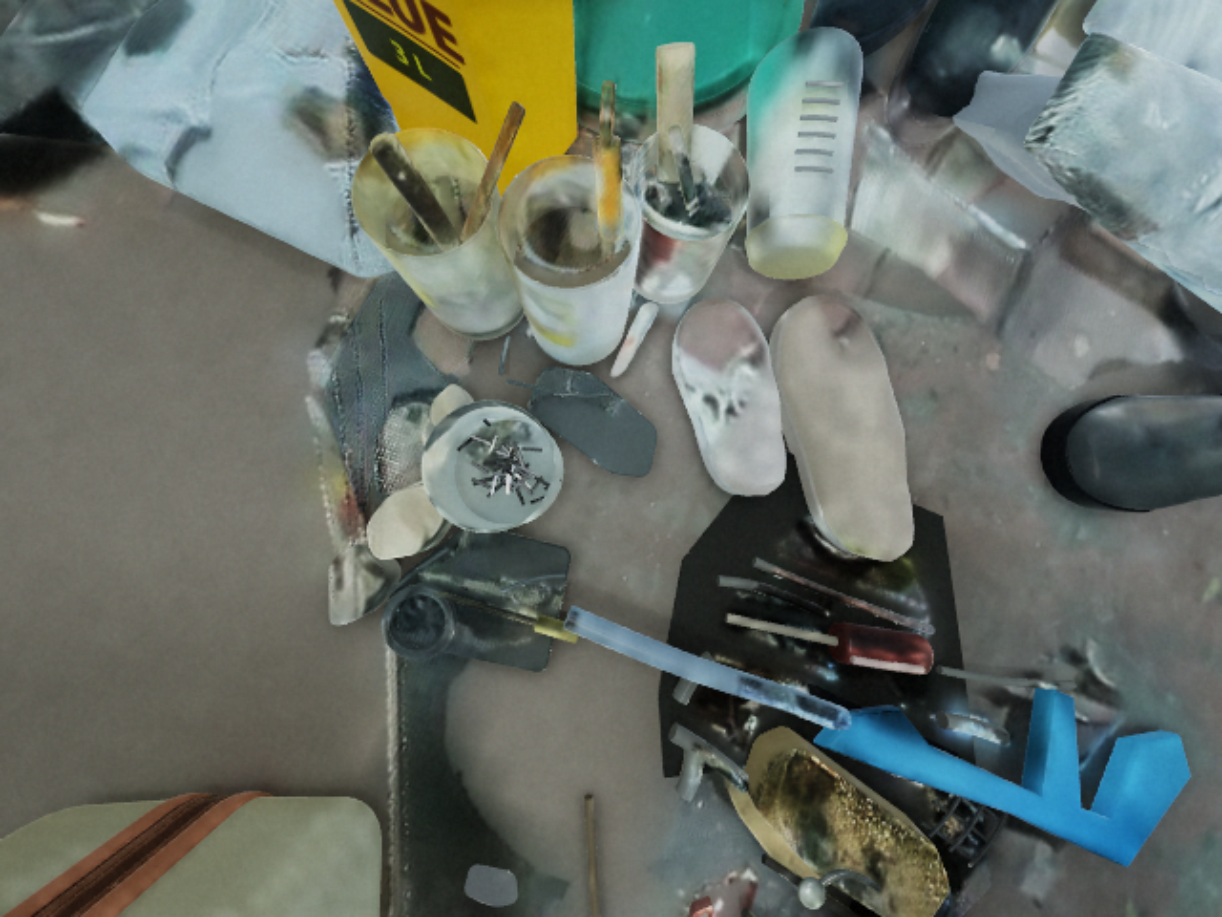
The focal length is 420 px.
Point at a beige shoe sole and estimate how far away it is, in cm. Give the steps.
Location: (827, 360)
Edges: (807, 298), (877, 559)
Size in the image = sqrt((877 - 807)^2 + (559 - 298)^2) = 270 px
Real size ≈ 19.8 cm
Distance = focal length * real size / size in the image = 420 * 19.8 / 270 = 30.8 cm
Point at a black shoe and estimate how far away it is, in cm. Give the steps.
Location: (1129, 459)
Edges: (1130, 395), (1132, 511)
Size in the image = sqrt((1132 - 1130)^2 + (511 - 395)^2) = 116 px
Real size ≈ 8.8 cm
Distance = focal length * real size / size in the image = 420 * 8.8 / 116 = 31.9 cm
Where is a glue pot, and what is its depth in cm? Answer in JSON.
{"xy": [438, 251], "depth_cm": 25.4}
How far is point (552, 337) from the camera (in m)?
0.276
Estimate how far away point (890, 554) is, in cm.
28.7
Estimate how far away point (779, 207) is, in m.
0.286
